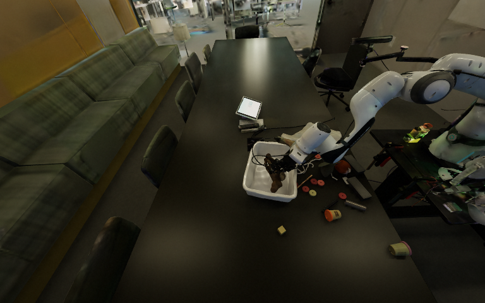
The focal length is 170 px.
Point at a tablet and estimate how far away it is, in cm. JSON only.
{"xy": [245, 110], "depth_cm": 138.1}
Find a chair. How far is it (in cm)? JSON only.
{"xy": [335, 83], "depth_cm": 226.1}
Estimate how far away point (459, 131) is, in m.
0.747
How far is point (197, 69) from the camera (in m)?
2.243
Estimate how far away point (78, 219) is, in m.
1.616
